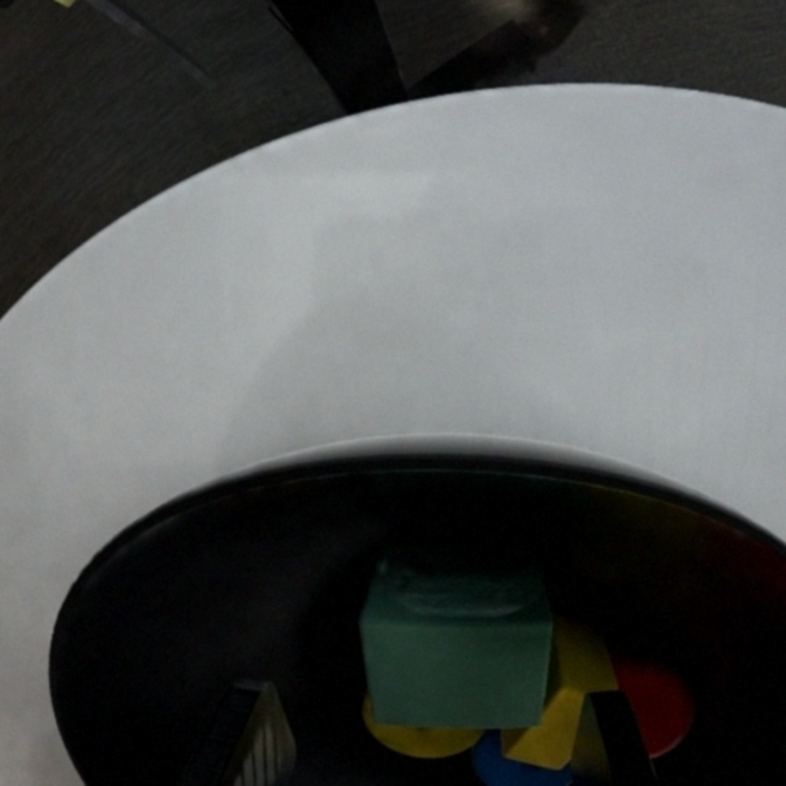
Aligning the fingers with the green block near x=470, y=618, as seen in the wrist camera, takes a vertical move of 0.7 centimetres up.
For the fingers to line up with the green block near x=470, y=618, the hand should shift 0.7 centimetres to the right.
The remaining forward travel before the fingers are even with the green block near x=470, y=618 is 1.9 centimetres.
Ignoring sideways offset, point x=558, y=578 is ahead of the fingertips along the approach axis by 5.4 centimetres.
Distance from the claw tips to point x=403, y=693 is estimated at 2.2 centimetres.
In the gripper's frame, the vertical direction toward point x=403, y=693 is down.
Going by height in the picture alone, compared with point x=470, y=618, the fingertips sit lower.
